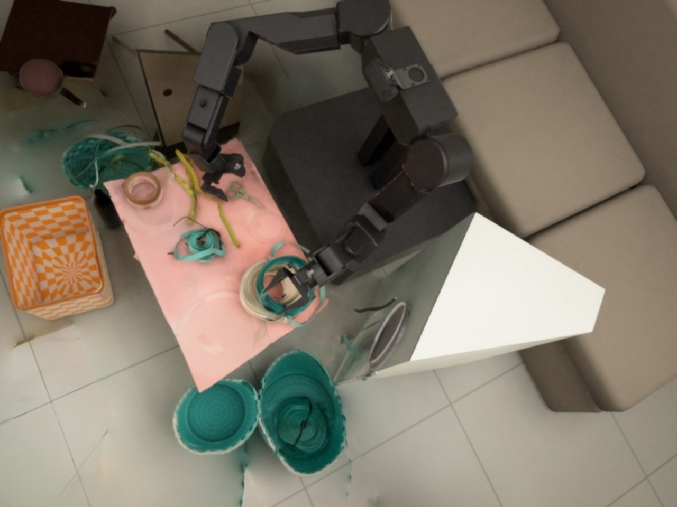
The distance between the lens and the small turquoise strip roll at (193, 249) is 4.9 feet.
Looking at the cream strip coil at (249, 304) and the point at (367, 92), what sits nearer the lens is the cream strip coil at (249, 304).
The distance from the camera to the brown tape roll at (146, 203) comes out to 5.0 feet.
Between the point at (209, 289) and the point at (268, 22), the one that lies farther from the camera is the point at (209, 289).
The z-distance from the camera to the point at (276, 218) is 5.4 feet.
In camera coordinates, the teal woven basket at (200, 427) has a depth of 5.6 feet.
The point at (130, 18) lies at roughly 6.7 feet from the camera.
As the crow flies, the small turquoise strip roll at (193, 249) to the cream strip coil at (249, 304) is 0.7 feet.
